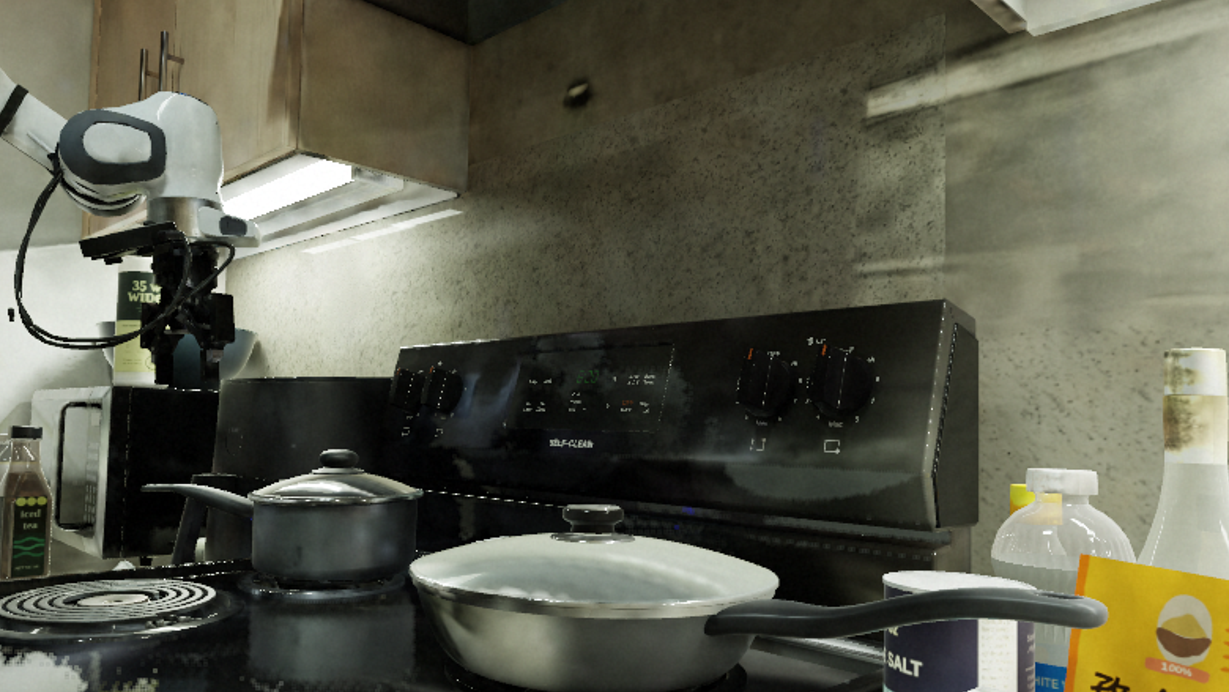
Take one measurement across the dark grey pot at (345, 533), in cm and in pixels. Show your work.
Actual size ≈ 7.7 cm
Opposite edges: (274, 576), (279, 503)
Apparent size = √((279 - 274)² + (576 - 503)²) = 73 px
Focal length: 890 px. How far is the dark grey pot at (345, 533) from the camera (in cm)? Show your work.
Distance from the camera = focal length · actual size / apparent size = 890 · 7.7 / 73 = 93.9 cm
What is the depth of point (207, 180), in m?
1.06
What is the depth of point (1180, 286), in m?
0.68
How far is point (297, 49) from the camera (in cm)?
115.2
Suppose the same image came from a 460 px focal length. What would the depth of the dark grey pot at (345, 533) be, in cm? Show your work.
Distance from the camera = focal length · actual size / apparent size = 460 · 7.7 / 73 = 48.5 cm
